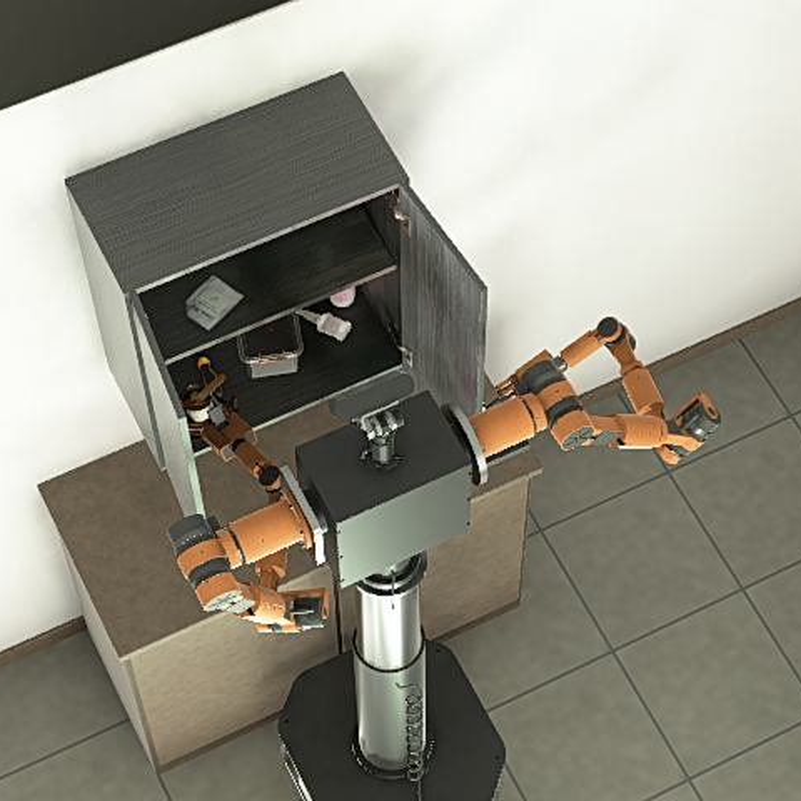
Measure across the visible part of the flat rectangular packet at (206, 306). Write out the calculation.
True size ≈ 10.7 cm
Endpoints: (193, 320), (228, 285)
Size in pixels = sqrt((228 - 193)^2 + (320 - 285)^2) = 49 px
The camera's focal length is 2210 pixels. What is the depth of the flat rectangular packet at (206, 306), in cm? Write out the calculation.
Distance = focal length * true size / size in pixels = 2210 * 10.7 / 49 = 482.6 cm
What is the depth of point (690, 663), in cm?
582.9
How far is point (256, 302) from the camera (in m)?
4.56
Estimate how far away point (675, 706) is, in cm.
576.6
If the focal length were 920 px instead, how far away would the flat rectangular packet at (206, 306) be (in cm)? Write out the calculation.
Distance = focal length * true size / size in pixels = 920 * 10.7 / 49 = 200.9 cm
